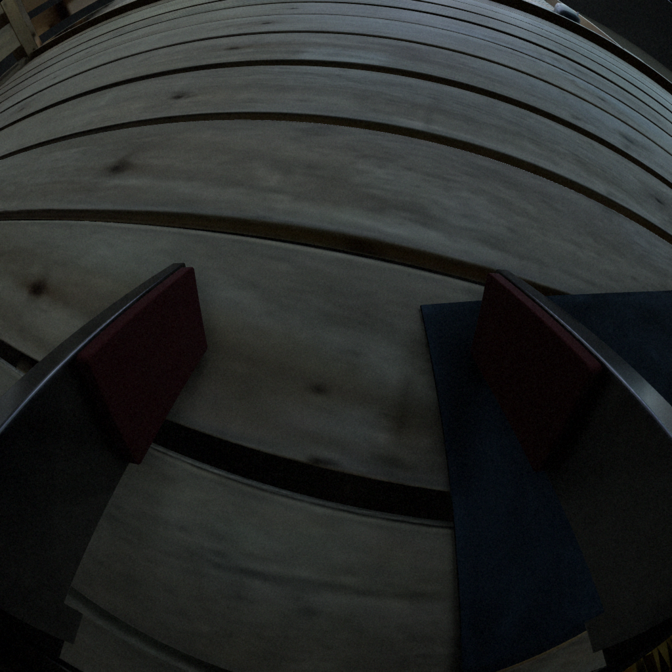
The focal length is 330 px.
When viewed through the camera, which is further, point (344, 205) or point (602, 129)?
point (602, 129)

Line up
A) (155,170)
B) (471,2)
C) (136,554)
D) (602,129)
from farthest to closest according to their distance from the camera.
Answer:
(471,2), (602,129), (155,170), (136,554)

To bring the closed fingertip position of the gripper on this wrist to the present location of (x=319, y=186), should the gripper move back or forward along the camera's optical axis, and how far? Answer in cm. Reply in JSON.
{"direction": "forward", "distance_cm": 3.1}

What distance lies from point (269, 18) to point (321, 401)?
0.34m

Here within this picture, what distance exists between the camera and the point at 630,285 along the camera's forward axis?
3.84 inches

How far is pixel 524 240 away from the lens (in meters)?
0.10

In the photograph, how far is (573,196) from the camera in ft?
0.37

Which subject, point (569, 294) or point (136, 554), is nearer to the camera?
point (136, 554)

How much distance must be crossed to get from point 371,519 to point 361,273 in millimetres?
68

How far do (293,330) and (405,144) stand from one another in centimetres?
9.4

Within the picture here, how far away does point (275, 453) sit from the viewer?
0.08 m

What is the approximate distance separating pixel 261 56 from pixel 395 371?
0.22 meters

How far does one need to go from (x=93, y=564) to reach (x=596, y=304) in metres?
0.19

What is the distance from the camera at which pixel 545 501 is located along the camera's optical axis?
70 millimetres

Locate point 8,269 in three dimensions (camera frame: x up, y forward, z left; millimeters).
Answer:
(33, 102, 164)

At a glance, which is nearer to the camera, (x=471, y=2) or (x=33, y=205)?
(x=33, y=205)

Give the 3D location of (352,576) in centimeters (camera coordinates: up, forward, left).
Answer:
(-6.1, 6.7, -0.4)

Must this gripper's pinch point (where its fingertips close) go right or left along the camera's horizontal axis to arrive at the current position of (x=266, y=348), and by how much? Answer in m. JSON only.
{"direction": "left", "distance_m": 0.020}

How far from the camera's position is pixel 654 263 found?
102 millimetres

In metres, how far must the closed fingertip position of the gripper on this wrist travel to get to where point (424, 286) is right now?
0.03

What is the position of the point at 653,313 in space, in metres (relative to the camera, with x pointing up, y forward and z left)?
(0.010, 0.091, -0.134)

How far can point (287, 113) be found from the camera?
0.13m

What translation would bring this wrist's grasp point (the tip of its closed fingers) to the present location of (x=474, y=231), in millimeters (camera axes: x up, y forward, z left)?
(30, 25, -47)

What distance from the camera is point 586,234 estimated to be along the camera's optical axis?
4.14 inches

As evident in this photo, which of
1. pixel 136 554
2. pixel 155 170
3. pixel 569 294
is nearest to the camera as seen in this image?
pixel 136 554

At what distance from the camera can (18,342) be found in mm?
88

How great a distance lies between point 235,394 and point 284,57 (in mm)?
206
